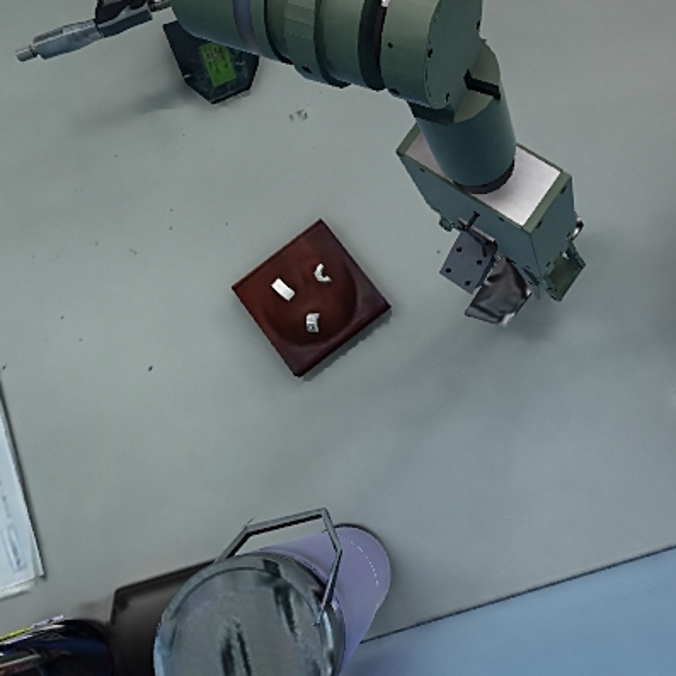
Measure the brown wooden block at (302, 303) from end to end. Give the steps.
Real span ≈ 10.2 cm
Opposite edges: (264, 333), (356, 262)
Apparent span = √((356 - 264)² + (333 - 262)²) = 116 px
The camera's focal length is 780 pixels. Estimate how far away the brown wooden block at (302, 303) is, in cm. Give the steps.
Depth = focal length · real span / apparent span = 780 · 10.2 / 116 = 68.6 cm
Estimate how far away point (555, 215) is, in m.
0.435
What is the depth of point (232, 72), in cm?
73.8
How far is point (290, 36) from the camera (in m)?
0.294
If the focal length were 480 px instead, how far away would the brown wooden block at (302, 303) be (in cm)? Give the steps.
Depth = focal length · real span / apparent span = 480 · 10.2 / 116 = 42.2 cm
